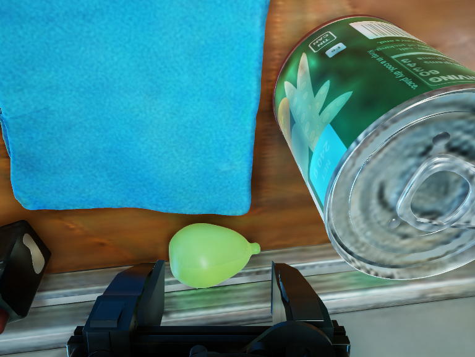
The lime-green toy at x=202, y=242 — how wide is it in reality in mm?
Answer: 40 mm
